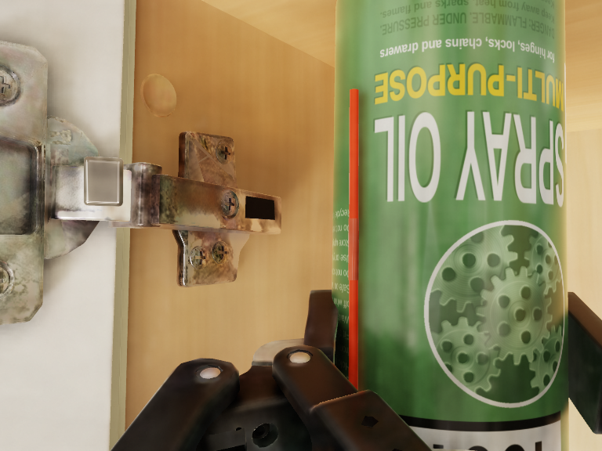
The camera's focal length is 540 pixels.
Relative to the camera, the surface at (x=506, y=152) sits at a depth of 4.8in.
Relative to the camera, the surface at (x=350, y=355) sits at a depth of 5.2in.
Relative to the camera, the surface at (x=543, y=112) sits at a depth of 5.0in.
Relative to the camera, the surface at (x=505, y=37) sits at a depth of 4.9in.
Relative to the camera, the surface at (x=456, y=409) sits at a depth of 4.7in.
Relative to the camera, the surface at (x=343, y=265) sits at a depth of 5.5in.
